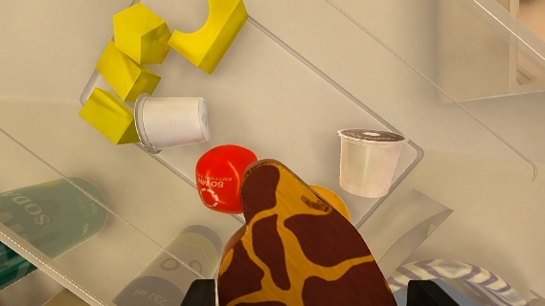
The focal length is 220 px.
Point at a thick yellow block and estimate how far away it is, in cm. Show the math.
Pixel: (118, 131)
Edges: (102, 133), (126, 103)
Size in pixels = √((126 − 102)² + (133 − 103)²) = 38 px
Real size ≈ 3.4 cm
Distance from the camera = focal length × real size / size in pixels = 220 × 3.4 / 38 = 19.7 cm
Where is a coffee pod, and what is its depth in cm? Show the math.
Pixel: (158, 118)
Edges: (136, 127), (207, 109)
Size in pixels = √((207 − 136)² + (127 − 109)²) = 73 px
Real size ≈ 5.7 cm
Distance from the camera = focal length × real size / size in pixels = 220 × 5.7 / 73 = 17.2 cm
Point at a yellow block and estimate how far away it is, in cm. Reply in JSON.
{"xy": [220, 0], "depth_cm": 15.9}
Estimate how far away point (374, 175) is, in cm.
15.6
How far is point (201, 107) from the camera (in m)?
0.180
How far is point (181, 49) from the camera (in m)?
0.166
